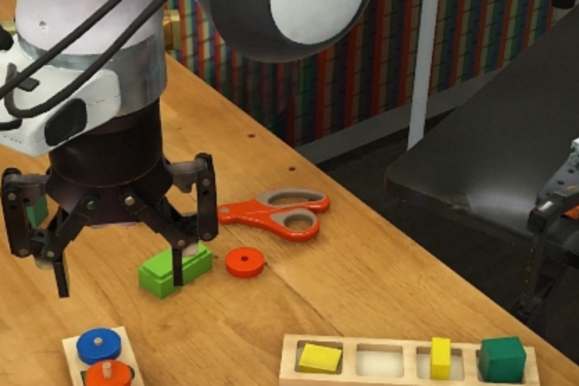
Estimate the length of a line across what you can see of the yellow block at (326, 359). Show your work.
True size ≈ 3.4 cm
Opposite edges: (300, 358), (341, 360)
Size in the image = √((341 − 300)² + (360 − 358)²) = 41 px
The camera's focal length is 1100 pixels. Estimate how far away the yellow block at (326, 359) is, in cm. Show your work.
Distance from the camera = focal length × true size ÷ size in the image = 1100 × 3.4 ÷ 41 = 91.2 cm
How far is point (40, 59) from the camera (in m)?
0.559
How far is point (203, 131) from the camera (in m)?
1.228
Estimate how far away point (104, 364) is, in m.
0.872
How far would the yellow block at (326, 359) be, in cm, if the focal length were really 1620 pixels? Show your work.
Distance from the camera = focal length × true size ÷ size in the image = 1620 × 3.4 ÷ 41 = 134.3 cm
